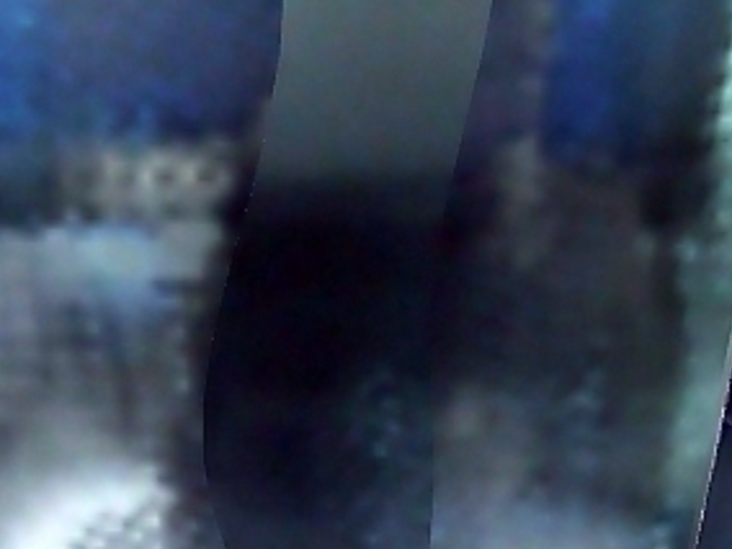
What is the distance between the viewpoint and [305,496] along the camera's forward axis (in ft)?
0.369

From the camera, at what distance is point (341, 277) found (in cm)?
10.1

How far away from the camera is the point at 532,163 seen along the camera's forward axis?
0.098 meters

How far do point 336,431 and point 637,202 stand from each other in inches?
1.38

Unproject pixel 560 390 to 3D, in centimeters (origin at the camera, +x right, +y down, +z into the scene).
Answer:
(1.9, 1.1, 10.9)

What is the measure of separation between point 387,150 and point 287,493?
3.7cm

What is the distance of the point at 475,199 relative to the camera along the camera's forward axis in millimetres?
100

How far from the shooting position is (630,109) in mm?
96

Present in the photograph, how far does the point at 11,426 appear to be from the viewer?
0.358 ft

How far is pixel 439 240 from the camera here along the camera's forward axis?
101 mm

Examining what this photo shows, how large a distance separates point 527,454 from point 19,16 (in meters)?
0.061

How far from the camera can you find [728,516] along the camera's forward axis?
13.3cm

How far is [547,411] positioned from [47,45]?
2.19 inches

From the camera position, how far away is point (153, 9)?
9.1 cm

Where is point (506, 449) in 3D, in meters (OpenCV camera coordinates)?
(0.014, 0.017, 0.112)

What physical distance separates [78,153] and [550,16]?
40mm

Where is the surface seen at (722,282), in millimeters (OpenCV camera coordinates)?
(32, 1, 104)
